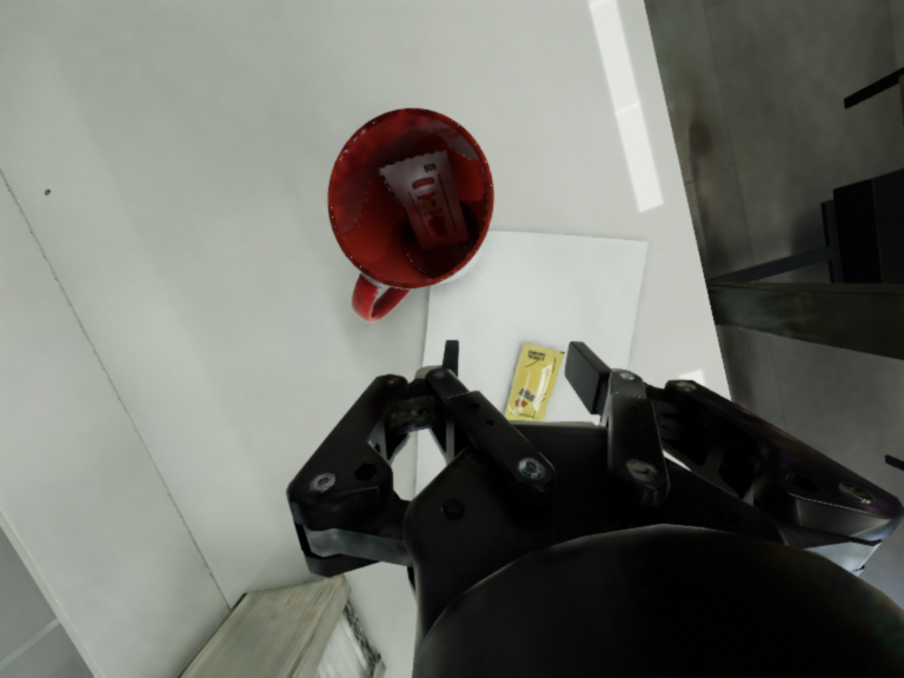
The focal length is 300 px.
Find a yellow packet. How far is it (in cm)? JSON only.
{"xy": [536, 370], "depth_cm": 26.6}
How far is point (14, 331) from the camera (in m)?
0.273
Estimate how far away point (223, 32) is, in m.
0.252
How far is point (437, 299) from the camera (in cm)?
26.8
